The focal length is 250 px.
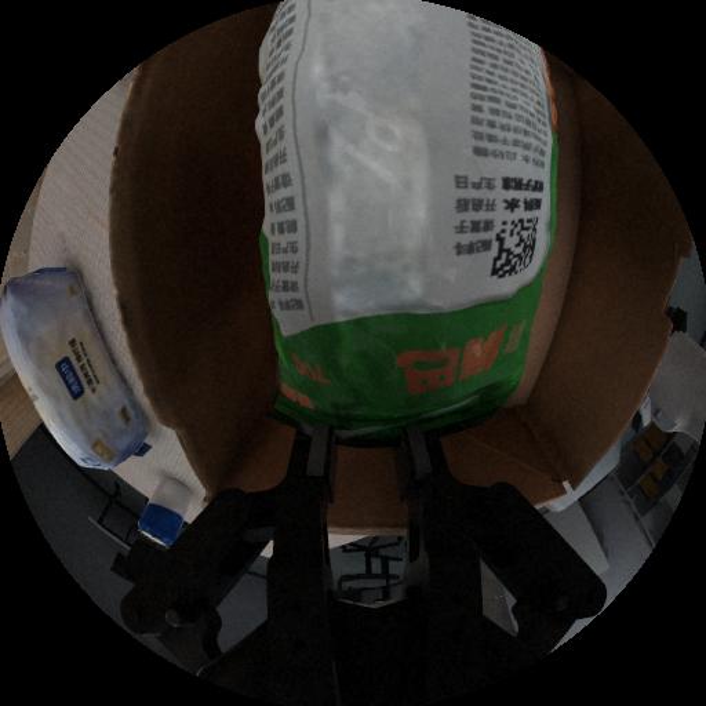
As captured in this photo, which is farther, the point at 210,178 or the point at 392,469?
the point at 392,469

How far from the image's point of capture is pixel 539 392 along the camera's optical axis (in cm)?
18.3

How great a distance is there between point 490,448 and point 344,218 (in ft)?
0.613

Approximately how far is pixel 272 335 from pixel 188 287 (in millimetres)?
90

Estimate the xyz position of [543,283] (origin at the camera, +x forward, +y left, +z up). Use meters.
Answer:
(0.149, -0.151, 0.055)

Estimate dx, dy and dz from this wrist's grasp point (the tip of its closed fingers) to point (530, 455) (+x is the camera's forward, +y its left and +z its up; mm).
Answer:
(55, -136, -54)

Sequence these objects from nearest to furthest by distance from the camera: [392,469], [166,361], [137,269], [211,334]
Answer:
[137,269] → [166,361] → [211,334] → [392,469]

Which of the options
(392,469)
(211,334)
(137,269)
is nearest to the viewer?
(137,269)

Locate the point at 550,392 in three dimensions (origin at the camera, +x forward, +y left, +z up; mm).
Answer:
(167, -174, -35)

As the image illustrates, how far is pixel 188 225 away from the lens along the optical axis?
0.242 ft

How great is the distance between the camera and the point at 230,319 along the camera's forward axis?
4.66 inches

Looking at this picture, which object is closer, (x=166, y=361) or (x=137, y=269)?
(x=137, y=269)

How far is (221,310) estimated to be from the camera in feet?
0.357

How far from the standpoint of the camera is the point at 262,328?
0.509 feet

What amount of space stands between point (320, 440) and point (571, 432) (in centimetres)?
19.4

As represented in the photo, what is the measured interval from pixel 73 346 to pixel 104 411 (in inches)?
3.02

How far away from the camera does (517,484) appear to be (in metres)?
0.128

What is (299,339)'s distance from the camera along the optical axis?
2.41 inches

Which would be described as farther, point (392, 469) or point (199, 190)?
point (392, 469)

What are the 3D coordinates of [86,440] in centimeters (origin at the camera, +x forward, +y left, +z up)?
(13.2, 26.8, -8.8)

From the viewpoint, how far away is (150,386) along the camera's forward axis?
0.229 feet

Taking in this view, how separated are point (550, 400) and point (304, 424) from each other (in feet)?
0.686

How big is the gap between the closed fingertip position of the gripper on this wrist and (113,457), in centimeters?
28.3

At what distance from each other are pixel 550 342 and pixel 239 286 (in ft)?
0.806

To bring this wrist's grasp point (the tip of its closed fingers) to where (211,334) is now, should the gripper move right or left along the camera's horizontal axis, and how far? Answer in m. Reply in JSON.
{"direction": "left", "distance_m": 0.072}

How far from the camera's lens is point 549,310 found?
15.9 cm

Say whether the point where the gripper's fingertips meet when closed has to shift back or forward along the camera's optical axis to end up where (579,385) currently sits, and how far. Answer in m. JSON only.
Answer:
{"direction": "forward", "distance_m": 0.038}
